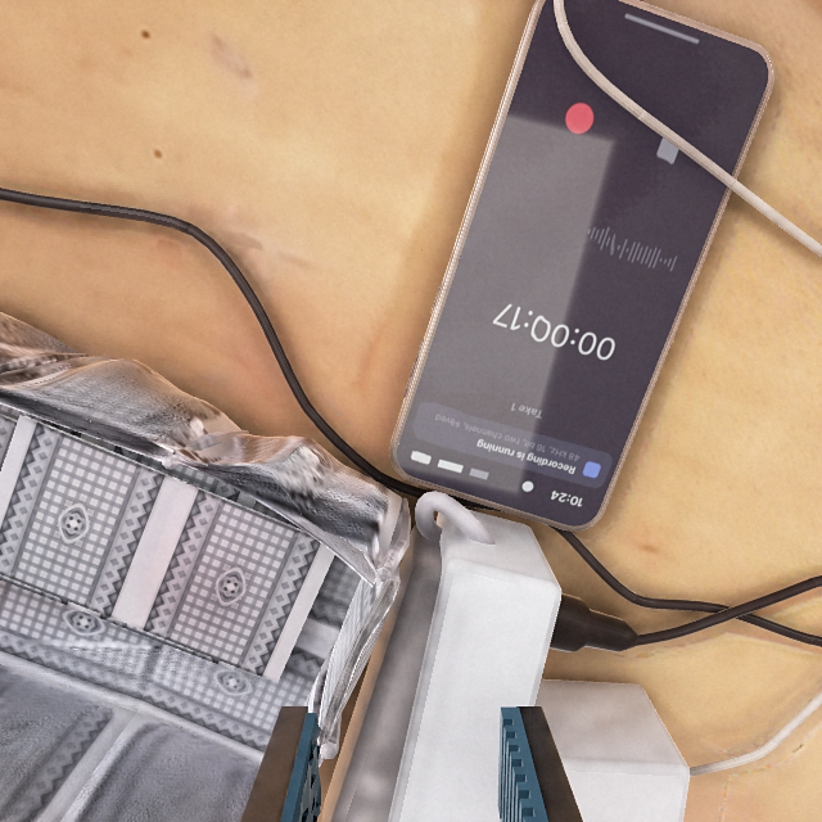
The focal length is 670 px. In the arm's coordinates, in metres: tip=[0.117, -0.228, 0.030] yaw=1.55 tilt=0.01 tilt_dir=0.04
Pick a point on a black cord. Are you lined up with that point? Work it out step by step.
Black cord: pixel (605, 633)
Spot straight below the gripper: (411, 625)
Offset right in the picture ≈ 0.068 m
Offset up in the picture ≈ -0.021 m
Picture right, in the arm's axes = (cos(yaw), sin(yaw)) = (cos(1.55), sin(1.55)) = (0.021, 1.000)
Picture up, in the arm's axes = (-sin(yaw), cos(yaw)) = (-1.000, 0.021)
Move = offset right · picture right + offset up · picture up = 0.068 · (0.021, 1.000) + (-0.021) · (-1.000, 0.021) = (0.022, 0.068) m
New position = tip + move = (0.117, -0.228) + (0.022, 0.068) = (0.139, -0.160) m
Length of the move = √(0.022² + 0.068²) = 0.071 m
Lined up (within 0.02 m)? 0.071 ≥ 0.02, so no
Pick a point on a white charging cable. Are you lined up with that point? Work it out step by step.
White charging cable: pixel (786, 226)
Spot straight below the gripper: (411, 625)
Offset right in the picture ≈ 0.120 m
Offset up in the picture ≈ 0.120 m
Picture right, in the arm's axes = (cos(yaw), sin(yaw)) = (cos(1.55), sin(1.55)) = (0.021, 1.000)
Picture up, in the arm's axes = (-sin(yaw), cos(yaw)) = (-1.000, 0.021)
Move = offset right · picture right + offset up · picture up = 0.120 · (0.021, 1.000) + 0.120 · (-1.000, 0.021) = (-0.117, 0.123) m
New position = tip + move = (0.117, -0.228) + (-0.117, 0.123) = (0.000, -0.105) m
Length of the move = √((-0.117)² + 0.123²) = 0.170 m
Lined up (within 0.02 m)? 0.170 ≥ 0.02, so no
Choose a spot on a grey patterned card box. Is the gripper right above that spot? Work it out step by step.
Grey patterned card box: pixel (54, 498)
Spot straight below the gripper: (411, 625)
Offset right in the picture ≈ -0.121 m
Offset up in the picture ≈ 0.028 m
Picture right, in the arm's axes = (cos(yaw), sin(yaw)) = (cos(1.55), sin(1.55)) = (0.021, 1.000)
Picture up, in the arm's axes = (-sin(yaw), cos(yaw)) = (-1.000, 0.021)
Move = offset right · picture right + offset up · picture up = -0.121 · (0.021, 1.000) + 0.028 · (-1.000, 0.021) = (-0.031, -0.120) m
New position = tip + move = (0.117, -0.228) + (-0.031, -0.120) = (0.086, -0.348) m
Length of the move = √((-0.031)² + (-0.120)²) = 0.124 m
Lined up (within 0.02 m)? 0.124 ≥ 0.02, so no
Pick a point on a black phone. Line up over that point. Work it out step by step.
Black phone: pixel (560, 206)
Spot straight below the gripper: (411, 625)
Offset right in the picture ≈ 0.047 m
Offset up in the picture ≈ 0.125 m
Picture right, in the arm's axes = (cos(yaw), sin(yaw)) = (cos(1.55), sin(1.55)) = (0.021, 1.000)
Picture up, in the arm's axes = (-sin(yaw), cos(yaw)) = (-1.000, 0.021)
Move = offset right · picture right + offset up · picture up = 0.047 · (0.021, 1.000) + 0.125 · (-1.000, 0.021) = (-0.124, 0.050) m
New position = tip + move = (0.117, -0.228) + (-0.124, 0.050) = (-0.007, -0.178) m
Length of the move = √((-0.124)² + 0.050²) = 0.134 m
Lined up to begin with (within 0.02 m)? 0.134 ≥ 0.02, so no
